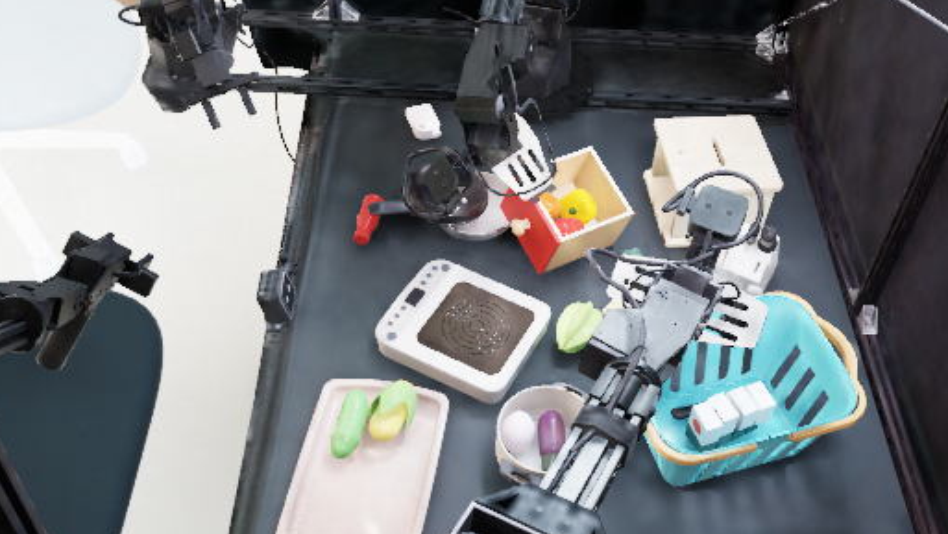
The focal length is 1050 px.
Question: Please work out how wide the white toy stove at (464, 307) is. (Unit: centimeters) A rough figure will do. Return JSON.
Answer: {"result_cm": 18}

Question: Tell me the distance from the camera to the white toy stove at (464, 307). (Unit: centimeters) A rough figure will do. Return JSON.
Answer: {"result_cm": 129}

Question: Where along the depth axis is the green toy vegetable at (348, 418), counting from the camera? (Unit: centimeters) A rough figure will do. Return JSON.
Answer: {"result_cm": 117}

